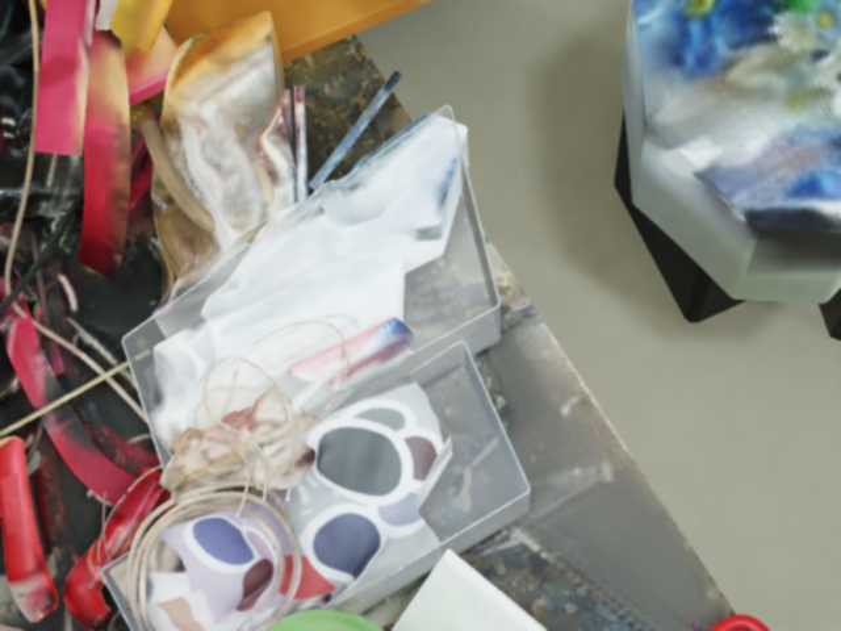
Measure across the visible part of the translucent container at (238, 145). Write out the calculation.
Physical span ≈ 9.1 cm
Edge pixels: (153, 166), (307, 156)
Span in pixels = √((307 - 153)² + (166 - 156)²) = 154 px
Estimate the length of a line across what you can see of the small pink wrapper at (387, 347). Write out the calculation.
Physical span ≈ 4.1 cm
Edge pixels: (348, 367), (413, 335)
Span in pixels = √((413 - 348)² + (367 - 335)²) = 72 px
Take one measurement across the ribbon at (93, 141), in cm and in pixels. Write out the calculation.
Physical span ≈ 5.8 cm
Edge pixels: (35, 141), (130, 141)
Span in pixels = 130 - 35 = 95 px
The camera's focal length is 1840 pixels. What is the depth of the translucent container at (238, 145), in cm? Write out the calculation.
Distance from the camera = focal length × physical span / span in pixels = 1840 × 9.1 / 154 = 108.7 cm
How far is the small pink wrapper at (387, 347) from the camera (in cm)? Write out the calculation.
Distance from the camera = focal length × physical span / span in pixels = 1840 × 4.1 / 72 = 104.8 cm
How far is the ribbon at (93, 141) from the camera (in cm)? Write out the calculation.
Distance from the camera = focal length × physical span / span in pixels = 1840 × 5.8 / 95 = 112.3 cm
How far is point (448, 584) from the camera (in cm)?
101.6
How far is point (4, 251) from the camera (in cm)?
114.6
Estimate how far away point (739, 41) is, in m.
1.285
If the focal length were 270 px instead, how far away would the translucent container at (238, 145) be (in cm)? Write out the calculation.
Distance from the camera = focal length × physical span / span in pixels = 270 × 9.1 / 154 = 16.0 cm
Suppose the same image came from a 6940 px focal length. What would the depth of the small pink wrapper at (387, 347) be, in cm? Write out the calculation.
Distance from the camera = focal length × physical span / span in pixels = 6940 × 4.1 / 72 = 395.2 cm
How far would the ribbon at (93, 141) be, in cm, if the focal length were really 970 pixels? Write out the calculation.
Distance from the camera = focal length × physical span / span in pixels = 970 × 5.8 / 95 = 59.2 cm
